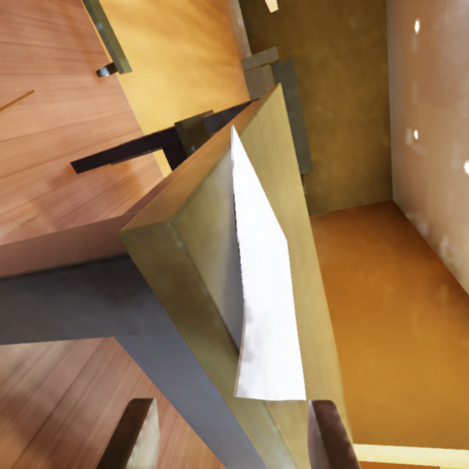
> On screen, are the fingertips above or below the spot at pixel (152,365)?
Below.
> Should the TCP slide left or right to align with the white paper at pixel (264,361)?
Right.
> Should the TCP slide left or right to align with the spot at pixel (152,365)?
Left.
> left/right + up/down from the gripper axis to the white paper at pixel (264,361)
0.015 m right, 0.017 m down.
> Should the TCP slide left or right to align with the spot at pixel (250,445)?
Right.
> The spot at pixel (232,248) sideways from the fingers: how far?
0.002 m left.
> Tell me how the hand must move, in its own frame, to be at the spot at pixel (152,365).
0.062 m left, 0.055 m down, 0.090 m forward.
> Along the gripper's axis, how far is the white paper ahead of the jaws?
0.047 m.
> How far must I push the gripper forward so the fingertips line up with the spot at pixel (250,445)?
0.118 m.
